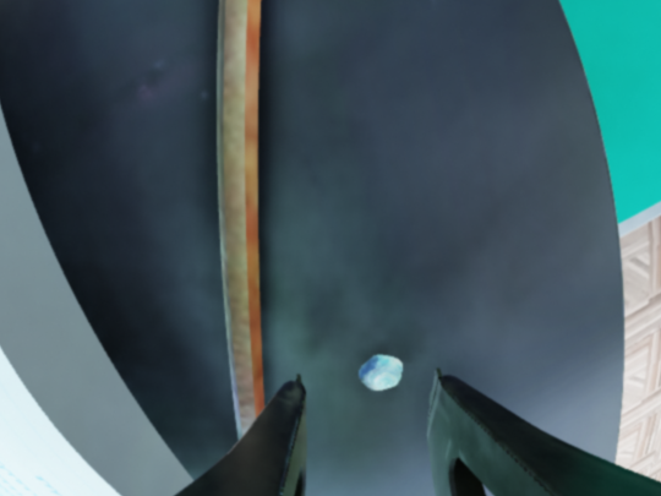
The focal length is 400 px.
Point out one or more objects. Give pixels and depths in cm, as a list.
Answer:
- pencil [241,102]: 6.8 cm
- bead [375,371]: 9.0 cm

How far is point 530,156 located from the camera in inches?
3.14

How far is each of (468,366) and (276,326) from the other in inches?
2.02

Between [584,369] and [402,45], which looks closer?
[402,45]

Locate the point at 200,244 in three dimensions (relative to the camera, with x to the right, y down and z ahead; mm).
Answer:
(-29, -1, 85)

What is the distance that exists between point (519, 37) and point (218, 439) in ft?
0.43

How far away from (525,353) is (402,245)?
0.163 ft

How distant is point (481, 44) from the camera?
0.07 m

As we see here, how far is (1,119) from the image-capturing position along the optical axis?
0.169 feet

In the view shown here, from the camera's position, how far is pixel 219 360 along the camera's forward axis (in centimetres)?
9.7

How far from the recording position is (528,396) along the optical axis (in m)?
0.10

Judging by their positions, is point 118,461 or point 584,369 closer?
point 118,461

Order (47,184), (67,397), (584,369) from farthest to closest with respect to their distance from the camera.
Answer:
1. (584,369)
2. (47,184)
3. (67,397)

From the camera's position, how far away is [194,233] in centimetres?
8.4

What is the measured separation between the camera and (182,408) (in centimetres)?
10.3

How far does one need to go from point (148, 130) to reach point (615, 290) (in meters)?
0.12

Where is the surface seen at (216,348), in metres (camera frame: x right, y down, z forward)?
(-0.028, 0.025, 0.095)

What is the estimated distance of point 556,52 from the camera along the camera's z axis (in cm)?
7.1
